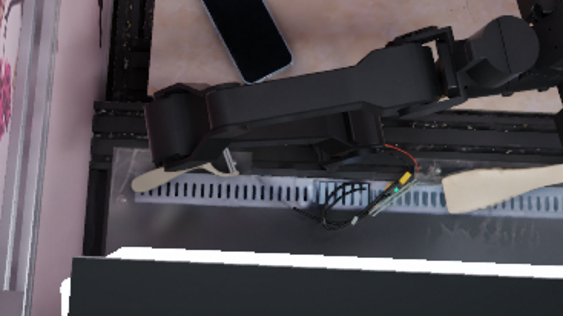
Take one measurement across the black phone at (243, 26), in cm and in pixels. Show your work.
Actual size ≈ 7.1 cm
Endpoints: (222, 38), (269, 13)
Size in pixels = √((269 − 222)² + (38 − 13)²) = 53 px
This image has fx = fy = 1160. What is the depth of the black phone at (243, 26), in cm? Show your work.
Depth = focal length × actual size / size in pixels = 1160 × 7.1 / 53 = 155.4 cm
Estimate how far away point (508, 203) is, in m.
1.48
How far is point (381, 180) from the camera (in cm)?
149.2
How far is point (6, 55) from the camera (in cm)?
104.4
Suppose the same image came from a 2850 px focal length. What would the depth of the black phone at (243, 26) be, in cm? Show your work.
Depth = focal length × actual size / size in pixels = 2850 × 7.1 / 53 = 381.8 cm
